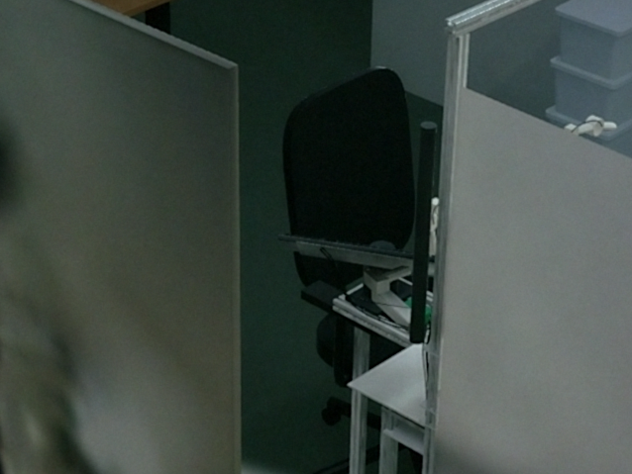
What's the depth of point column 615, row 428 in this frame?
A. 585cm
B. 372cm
B. 372cm

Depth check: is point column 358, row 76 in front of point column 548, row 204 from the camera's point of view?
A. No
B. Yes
A. No

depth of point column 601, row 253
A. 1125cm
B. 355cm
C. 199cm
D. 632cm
B. 355cm

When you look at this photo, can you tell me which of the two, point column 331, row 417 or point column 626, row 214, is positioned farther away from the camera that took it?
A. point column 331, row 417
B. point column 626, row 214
A. point column 331, row 417

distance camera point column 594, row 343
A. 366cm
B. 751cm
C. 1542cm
A. 366cm

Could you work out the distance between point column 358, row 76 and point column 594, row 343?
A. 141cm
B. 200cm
A. 141cm

